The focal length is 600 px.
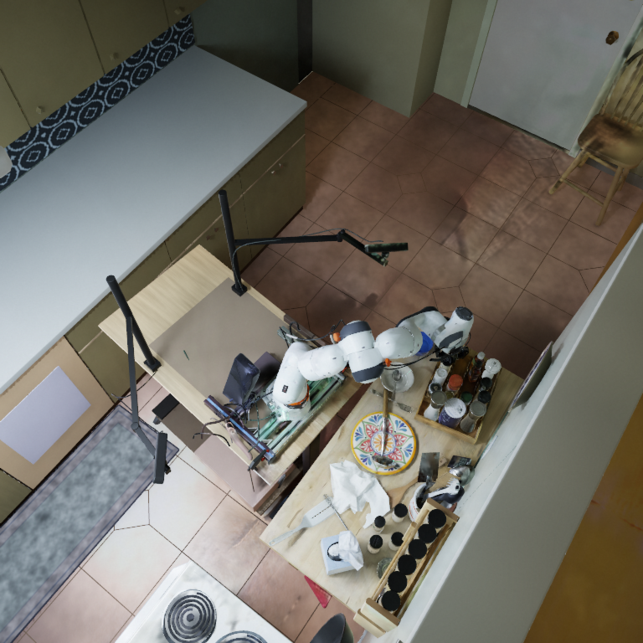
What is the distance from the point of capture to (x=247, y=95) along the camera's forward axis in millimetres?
3472

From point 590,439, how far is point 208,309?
2028 millimetres

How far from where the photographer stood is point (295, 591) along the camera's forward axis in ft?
10.005

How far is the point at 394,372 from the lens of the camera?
2625 millimetres

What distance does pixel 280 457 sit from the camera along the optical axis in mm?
2509

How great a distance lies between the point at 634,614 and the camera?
118.82 inches

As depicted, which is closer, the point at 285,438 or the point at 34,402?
the point at 285,438

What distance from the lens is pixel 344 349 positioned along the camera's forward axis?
2.067m

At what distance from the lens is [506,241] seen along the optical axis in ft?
13.733

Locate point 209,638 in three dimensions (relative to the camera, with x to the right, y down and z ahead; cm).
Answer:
(-39.3, 111.3, 212.0)

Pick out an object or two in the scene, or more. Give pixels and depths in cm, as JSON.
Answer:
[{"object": "steel turner", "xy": [429, 460], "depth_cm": 219.7}, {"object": "blue tissue box", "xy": [348, 552], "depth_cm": 212.6}, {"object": "crumpled white paper towel", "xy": [353, 487], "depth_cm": 237.8}, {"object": "colourful patterned round plate", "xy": [400, 439], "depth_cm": 248.9}]

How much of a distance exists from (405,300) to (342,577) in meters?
2.068

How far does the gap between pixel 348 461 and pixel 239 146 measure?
181.0 centimetres

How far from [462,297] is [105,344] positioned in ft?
7.294

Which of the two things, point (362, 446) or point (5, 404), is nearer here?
point (362, 446)

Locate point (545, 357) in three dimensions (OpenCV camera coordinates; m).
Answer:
(0.661, 0.107, 1.781)

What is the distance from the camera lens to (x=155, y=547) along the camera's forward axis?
3.144 m

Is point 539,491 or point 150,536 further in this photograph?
point 150,536
